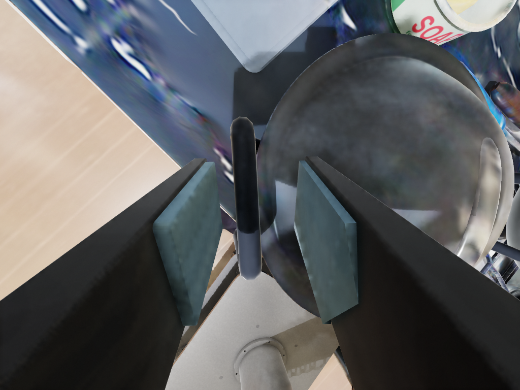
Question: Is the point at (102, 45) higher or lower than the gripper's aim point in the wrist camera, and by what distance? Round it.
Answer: 8 centimetres up.

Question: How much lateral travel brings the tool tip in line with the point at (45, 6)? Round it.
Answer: 17 centimetres left.

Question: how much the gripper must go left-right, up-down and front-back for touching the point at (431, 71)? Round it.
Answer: 9 centimetres right; 5 centimetres up; 5 centimetres forward.

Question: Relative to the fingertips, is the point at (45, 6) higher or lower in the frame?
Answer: Higher.

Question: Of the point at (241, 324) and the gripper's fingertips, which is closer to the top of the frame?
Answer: The gripper's fingertips.

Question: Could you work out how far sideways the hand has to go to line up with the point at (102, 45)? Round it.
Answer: 13 centimetres left.

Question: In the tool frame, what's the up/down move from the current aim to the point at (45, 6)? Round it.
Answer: 10 centimetres up.

